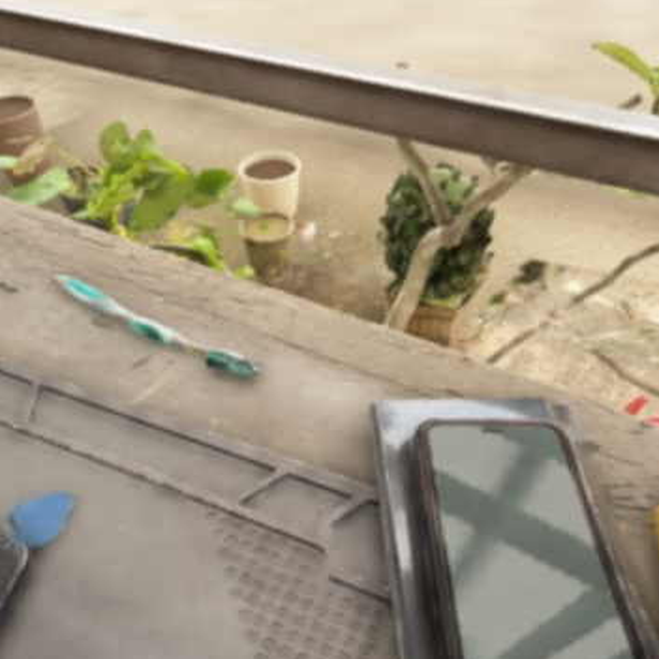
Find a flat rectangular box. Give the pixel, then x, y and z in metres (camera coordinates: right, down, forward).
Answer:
(404, 551), at (0.034, 0.101, 0.241)

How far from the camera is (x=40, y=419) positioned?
1.074 ft

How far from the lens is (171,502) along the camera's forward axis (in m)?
0.282

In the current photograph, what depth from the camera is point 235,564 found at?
255mm

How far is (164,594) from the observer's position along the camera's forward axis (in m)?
0.243

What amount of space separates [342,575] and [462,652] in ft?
0.220

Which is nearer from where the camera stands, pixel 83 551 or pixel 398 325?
pixel 83 551

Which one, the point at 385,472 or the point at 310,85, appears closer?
the point at 385,472

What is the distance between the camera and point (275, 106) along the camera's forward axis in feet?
1.175

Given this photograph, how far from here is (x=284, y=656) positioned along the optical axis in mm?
221

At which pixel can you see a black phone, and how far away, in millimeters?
(490,536), 236 millimeters

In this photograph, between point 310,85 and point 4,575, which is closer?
point 4,575

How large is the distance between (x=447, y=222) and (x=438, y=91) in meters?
0.355

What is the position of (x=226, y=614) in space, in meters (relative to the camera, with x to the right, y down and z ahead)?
(-0.047, 0.130, 0.235)

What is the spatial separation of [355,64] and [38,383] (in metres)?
0.262

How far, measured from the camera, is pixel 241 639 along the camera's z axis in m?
0.227

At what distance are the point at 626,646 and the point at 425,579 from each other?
0.267 ft

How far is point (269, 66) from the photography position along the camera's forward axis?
34.6 cm

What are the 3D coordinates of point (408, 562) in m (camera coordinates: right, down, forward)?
(0.035, 0.105, 0.237)
